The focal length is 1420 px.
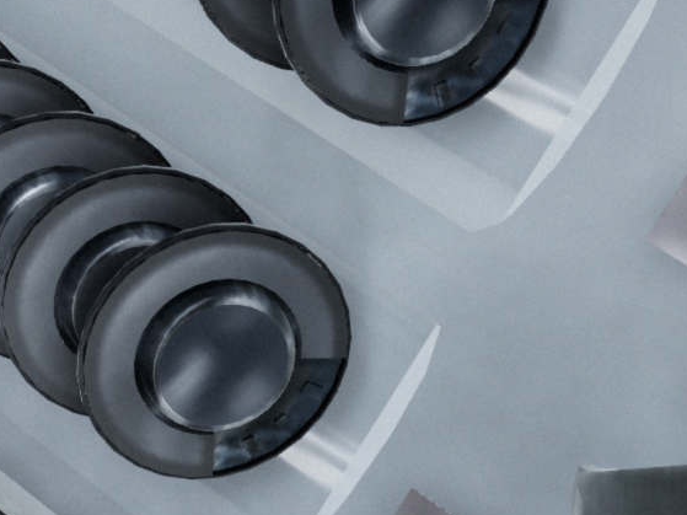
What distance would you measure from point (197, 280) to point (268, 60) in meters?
0.026

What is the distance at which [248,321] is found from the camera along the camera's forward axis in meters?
0.158

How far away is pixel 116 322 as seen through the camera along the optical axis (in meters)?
0.154

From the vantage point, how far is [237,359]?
159 millimetres

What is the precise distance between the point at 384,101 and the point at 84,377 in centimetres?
4.5

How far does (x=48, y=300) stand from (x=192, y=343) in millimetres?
18

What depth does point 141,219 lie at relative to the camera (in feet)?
0.524

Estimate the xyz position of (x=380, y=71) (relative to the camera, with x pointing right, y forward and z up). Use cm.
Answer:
(0.4, 15.5, 2.0)

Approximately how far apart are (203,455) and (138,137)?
1.49 inches

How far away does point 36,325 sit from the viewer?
0.160m

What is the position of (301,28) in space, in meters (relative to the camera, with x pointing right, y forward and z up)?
(-0.004, 0.150, 0.024)

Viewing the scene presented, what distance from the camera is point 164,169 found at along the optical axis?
0.159 metres

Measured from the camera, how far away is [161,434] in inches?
6.36

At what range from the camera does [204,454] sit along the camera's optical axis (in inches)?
6.48

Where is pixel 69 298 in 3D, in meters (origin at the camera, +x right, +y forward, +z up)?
(-0.031, 0.159, -0.005)

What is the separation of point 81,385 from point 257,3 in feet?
0.152

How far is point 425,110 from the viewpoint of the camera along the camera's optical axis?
0.160 metres
